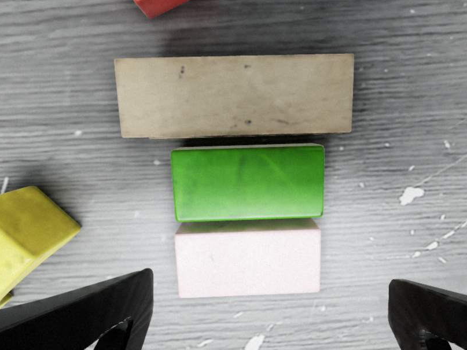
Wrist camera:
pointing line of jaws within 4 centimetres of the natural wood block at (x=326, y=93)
No
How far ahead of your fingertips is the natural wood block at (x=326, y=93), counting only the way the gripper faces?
About 1.3 centimetres along the axis.
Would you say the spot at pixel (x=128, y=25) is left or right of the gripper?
The spot at pixel (x=128, y=25)? left.
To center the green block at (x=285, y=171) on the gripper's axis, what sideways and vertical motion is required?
The move is 0.8 centimetres to the right and 3.4 centimetres up.
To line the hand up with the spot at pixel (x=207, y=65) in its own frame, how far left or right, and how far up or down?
To center the spot at pixel (x=207, y=65) on the tool axis, the gripper moves 1.9 centimetres to the left and 7.0 centimetres up.
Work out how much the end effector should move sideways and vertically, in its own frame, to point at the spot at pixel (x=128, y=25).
In the gripper's own frame, pointing the fingers straight at the spot at pixel (x=128, y=25) calls for a shift of 5.5 centimetres to the left and 9.2 centimetres up.
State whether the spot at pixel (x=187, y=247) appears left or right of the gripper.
Hmm, left.
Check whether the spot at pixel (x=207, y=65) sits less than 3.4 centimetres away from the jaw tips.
No
